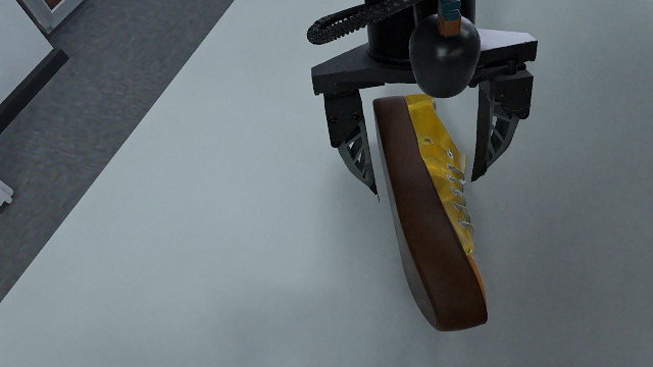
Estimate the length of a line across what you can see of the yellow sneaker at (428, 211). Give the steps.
Real span: about 6.0 cm
Opposite edges: (392, 219), (466, 204)
Span in pixels = sqrt((466 - 392)^2 + (219 - 204)^2) = 76 px
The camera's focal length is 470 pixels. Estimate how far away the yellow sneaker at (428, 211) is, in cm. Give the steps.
Distance from the camera = focal length * real span / span in pixels = 470 * 6.0 / 76 = 37.1 cm
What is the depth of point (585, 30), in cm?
53.9
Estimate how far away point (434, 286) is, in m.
0.316
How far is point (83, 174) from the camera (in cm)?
159.2
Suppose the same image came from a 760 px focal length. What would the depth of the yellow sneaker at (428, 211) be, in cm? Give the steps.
Distance from the camera = focal length * real span / span in pixels = 760 * 6.0 / 76 = 60.0 cm
